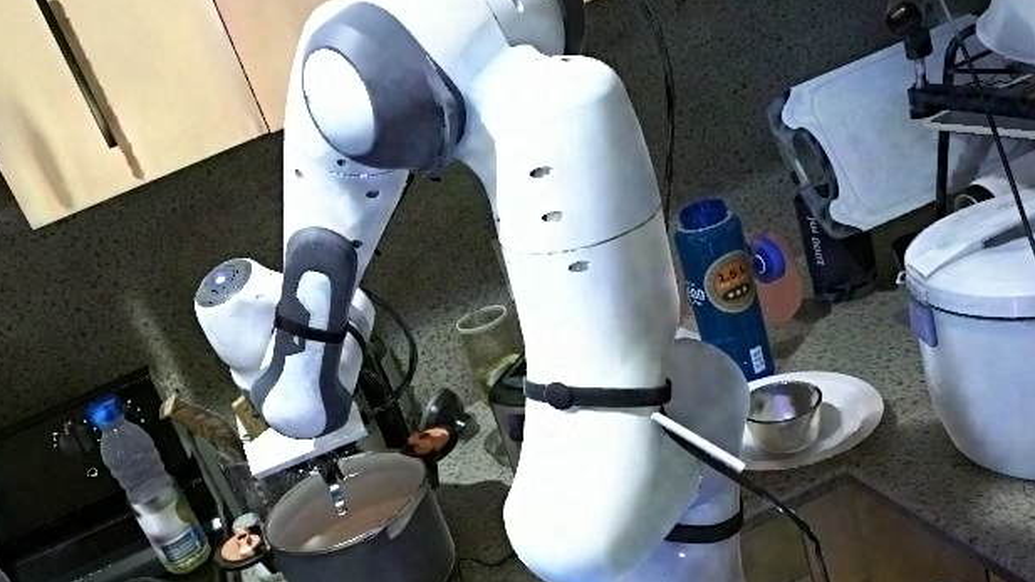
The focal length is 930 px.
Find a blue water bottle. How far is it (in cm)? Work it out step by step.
Position in the image: (720, 254)
Edge pixels: (691, 300), (755, 283)
Apparent span = sqrt((755 - 691)^2 + (300 - 283)^2) = 66 px
Real span ≈ 9.0 cm
Depth = focal length * real span / apparent span = 930 * 9.0 / 66 = 126.8 cm
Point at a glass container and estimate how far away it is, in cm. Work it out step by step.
Position in the image: (482, 351)
Edge pixels: (469, 364), (519, 346)
Apparent span = sqrt((519 - 469)^2 + (364 - 346)^2) = 53 px
Real span ≈ 8.9 cm
Depth = focal length * real span / apparent span = 930 * 8.9 / 53 = 156.2 cm
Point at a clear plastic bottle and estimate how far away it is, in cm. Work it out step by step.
Position in the image: (173, 550)
Edge pixels: (112, 422), (195, 568)
Apparent span = sqrt((195 - 112)^2 + (568 - 422)^2) = 168 px
Real span ≈ 25.0 cm
Depth = focal length * real span / apparent span = 930 * 25.0 / 168 = 138.4 cm
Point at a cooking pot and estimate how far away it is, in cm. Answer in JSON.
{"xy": [426, 559], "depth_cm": 117.6}
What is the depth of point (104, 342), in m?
1.487
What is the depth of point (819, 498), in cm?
118.8
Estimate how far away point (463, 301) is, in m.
1.604
